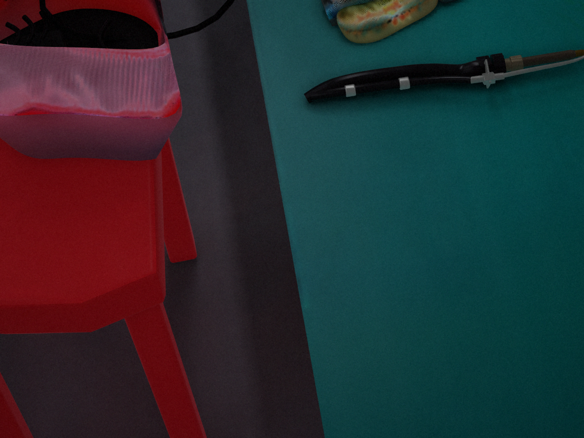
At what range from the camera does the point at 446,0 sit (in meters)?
1.045

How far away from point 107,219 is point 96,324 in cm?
9.6

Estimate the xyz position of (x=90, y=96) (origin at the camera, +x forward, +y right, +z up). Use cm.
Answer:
(125.6, -17.7, 10.8)

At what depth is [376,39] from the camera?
1.031 m

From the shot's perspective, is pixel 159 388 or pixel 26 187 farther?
pixel 159 388

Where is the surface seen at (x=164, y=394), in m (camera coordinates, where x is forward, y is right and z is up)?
(1.476, -0.131, -0.181)

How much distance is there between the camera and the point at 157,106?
124.8 centimetres

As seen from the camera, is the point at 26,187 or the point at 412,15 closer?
the point at 412,15

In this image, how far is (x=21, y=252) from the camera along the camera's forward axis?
129.2 cm

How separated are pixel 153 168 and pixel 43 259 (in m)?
0.136

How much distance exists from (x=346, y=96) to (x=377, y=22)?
0.072m

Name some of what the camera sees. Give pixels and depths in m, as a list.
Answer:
- black soldering iron [341,87]: 0.992 m

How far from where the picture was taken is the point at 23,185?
52.48 inches

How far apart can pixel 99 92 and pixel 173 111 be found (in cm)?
6.9

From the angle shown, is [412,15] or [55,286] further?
[55,286]

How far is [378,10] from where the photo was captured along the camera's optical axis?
1035 millimetres

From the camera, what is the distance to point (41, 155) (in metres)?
1.340

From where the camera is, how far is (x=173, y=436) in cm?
156.0
